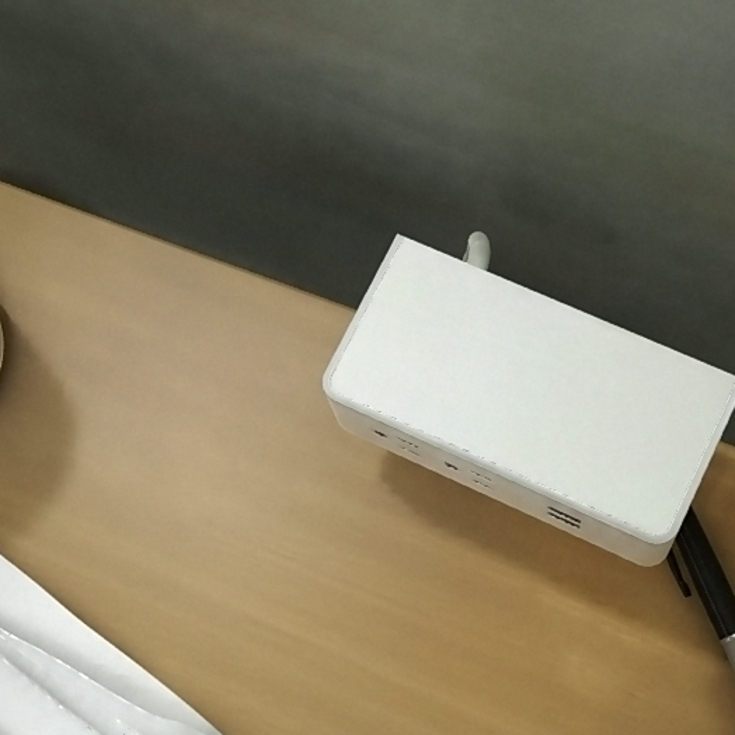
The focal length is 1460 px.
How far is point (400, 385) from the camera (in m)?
0.534
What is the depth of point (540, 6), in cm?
54.2
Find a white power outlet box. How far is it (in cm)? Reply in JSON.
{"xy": [553, 429], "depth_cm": 52.3}
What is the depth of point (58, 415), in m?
0.631
